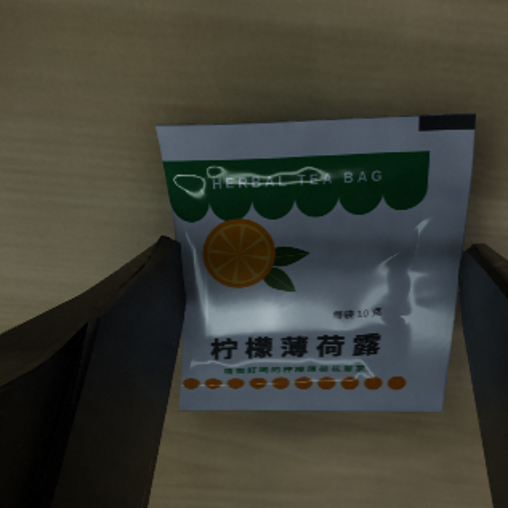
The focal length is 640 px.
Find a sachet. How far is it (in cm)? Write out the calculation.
Pixel: (326, 318)
Opposite edges: (182, 262), (459, 262)
Apparent span = 459 - 182 = 277 px
Actual span: about 6.4 cm
Depth = focal length * actual span / apparent span = 640 * 6.4 / 277 = 14.8 cm
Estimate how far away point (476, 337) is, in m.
0.135
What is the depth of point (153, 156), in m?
0.162
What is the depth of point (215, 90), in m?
0.154
